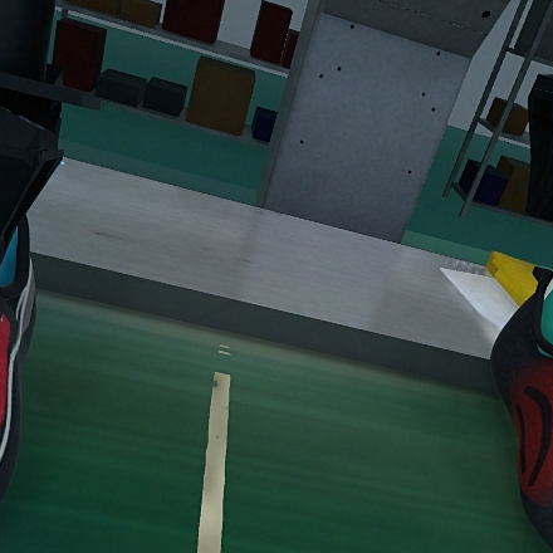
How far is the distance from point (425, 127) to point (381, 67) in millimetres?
88

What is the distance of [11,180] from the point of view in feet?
0.957

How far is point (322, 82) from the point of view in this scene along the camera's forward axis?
0.782 meters

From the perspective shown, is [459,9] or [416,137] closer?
[459,9]

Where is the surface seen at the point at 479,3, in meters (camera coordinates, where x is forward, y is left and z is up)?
(0.714, -0.208, 0.279)

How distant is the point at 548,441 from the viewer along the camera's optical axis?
1.329ft

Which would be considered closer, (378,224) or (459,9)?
(459,9)

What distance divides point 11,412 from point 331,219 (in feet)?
1.945

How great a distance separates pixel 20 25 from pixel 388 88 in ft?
1.842

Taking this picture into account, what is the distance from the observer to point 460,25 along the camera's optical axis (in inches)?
29.15

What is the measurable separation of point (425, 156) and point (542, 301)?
36.9cm

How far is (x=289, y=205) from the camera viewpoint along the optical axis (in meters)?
0.840

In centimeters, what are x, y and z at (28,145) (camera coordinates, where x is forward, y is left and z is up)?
(28.6, 10.3, 5.4)

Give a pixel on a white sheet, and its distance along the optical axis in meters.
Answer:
(476, 293), 0.665 meters

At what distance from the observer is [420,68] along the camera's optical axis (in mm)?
779

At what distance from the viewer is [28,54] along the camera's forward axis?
0.295 meters

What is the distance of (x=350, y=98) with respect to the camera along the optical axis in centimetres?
79.0
